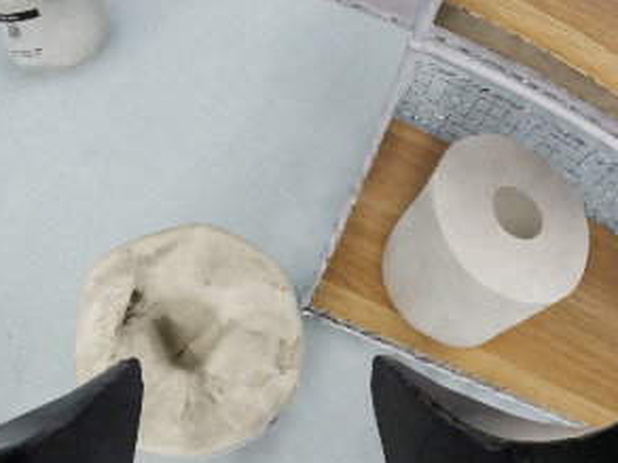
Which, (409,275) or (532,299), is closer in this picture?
(532,299)

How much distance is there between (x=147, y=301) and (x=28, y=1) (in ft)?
1.024

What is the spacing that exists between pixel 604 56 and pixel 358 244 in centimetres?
24.4

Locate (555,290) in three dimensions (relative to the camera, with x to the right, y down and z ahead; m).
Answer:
(0.139, 0.029, 0.246)

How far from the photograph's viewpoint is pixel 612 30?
0.139m

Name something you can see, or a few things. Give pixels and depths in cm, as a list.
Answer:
- cream paper roll (204,332): 23.1 cm
- white unwrapped paper roll (451,248): 24.7 cm

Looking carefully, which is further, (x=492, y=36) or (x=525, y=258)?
(x=525, y=258)

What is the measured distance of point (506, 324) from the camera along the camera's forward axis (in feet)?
0.911

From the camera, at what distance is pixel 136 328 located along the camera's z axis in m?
0.200

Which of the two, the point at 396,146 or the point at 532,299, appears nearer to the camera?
the point at 532,299

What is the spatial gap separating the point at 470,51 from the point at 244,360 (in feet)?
1.561

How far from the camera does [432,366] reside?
32.9 cm

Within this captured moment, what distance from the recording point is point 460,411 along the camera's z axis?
3.66 inches

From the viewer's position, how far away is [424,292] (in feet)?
0.954

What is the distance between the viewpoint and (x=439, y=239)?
0.838ft

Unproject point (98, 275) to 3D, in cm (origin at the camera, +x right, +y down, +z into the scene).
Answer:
(-9.8, 1.9, 20.9)

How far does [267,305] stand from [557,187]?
19.9cm

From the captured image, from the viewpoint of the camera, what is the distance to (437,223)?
25.4cm
